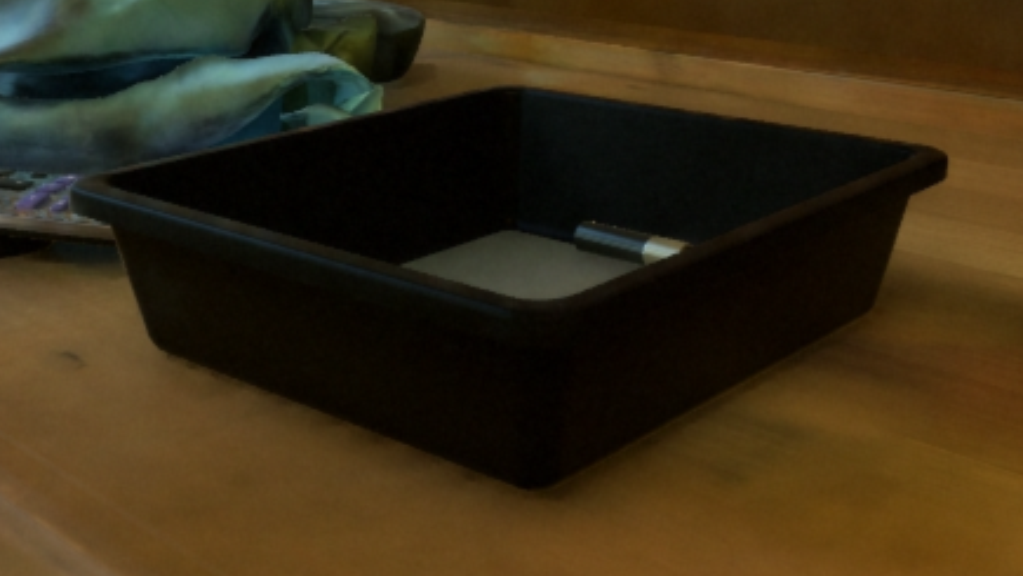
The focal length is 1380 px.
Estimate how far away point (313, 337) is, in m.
0.32
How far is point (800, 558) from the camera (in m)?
0.27
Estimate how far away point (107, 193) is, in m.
0.35
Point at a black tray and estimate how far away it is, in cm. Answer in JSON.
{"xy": [351, 269], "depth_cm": 29.4}
